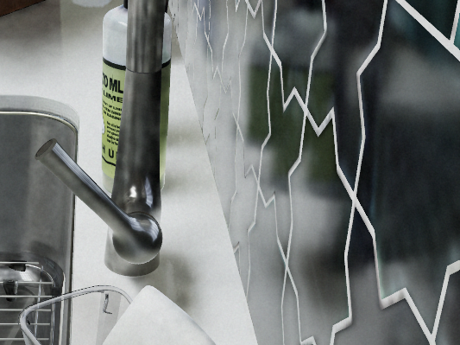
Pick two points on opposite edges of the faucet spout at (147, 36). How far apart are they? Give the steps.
Physical size ≈ 2.7 cm
Edges: (126, 35), (162, 37)
Apparent size = √((162 − 126)² + (37 − 35)²) = 36 px
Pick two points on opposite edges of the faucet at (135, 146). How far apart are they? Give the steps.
Physical size ≈ 3.3 cm
Edges: (117, 146), (159, 146)
Apparent size = 159 − 117 = 42 px
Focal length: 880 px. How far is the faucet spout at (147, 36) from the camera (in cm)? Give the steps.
Depth = focal length × physical size / apparent size = 880 × 2.7 / 36 = 66.0 cm
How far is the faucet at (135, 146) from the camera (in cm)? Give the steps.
Depth = focal length × physical size / apparent size = 880 × 3.3 / 42 = 69.1 cm
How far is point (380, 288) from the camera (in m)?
0.38
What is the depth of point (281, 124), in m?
0.57
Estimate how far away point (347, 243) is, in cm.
42.4
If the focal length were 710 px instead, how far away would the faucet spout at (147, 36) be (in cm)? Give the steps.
Depth = focal length × physical size / apparent size = 710 × 2.7 / 36 = 53.3 cm
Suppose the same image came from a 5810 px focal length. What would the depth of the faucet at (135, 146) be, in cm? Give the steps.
Depth = focal length × physical size / apparent size = 5810 × 3.3 / 42 = 456.5 cm
